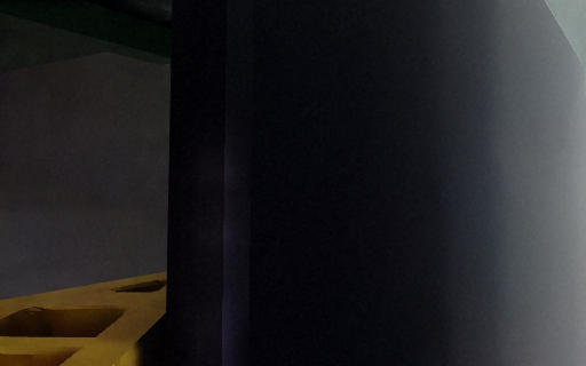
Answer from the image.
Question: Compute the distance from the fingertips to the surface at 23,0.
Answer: The distance from the fingertips to the surface at 23,0 is 12.5 in.

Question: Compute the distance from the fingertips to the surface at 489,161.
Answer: The distance from the fingertips to the surface at 489,161 is 1.6 in.

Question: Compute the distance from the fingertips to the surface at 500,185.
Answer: The distance from the fingertips to the surface at 500,185 is 1.8 in.

